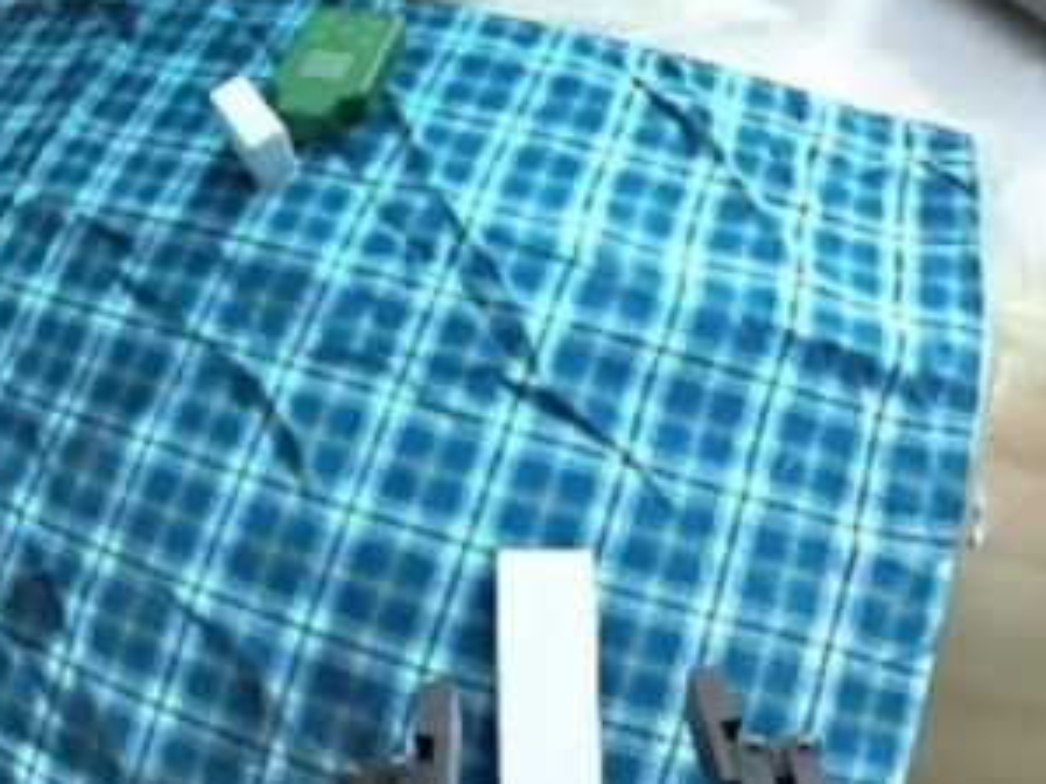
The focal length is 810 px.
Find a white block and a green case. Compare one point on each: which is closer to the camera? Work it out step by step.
White block: at (533, 656), depth ≈ 22.1 cm
Green case: at (348, 68), depth ≈ 27.5 cm
Depths: 22.1 < 27.5
Closer: white block
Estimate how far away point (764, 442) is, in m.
0.256
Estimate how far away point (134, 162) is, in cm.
27.4
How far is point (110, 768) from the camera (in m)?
0.211
